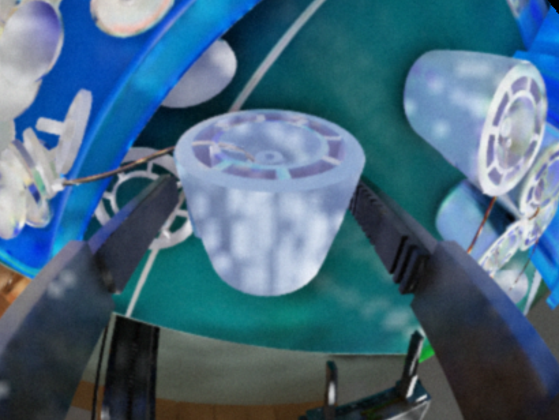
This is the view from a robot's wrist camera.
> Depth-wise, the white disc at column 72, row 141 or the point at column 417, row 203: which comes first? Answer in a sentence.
From the camera's viewpoint, the closer of the white disc at column 72, row 141 and the point at column 417, row 203 is the white disc at column 72, row 141.
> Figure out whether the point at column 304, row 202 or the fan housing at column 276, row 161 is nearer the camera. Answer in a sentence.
The nearer to the camera, of the fan housing at column 276, row 161 and the point at column 304, row 202, is the point at column 304, row 202.
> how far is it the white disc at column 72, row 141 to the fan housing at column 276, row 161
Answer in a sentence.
The white disc at column 72, row 141 and the fan housing at column 276, row 161 sit about 67 mm from each other.
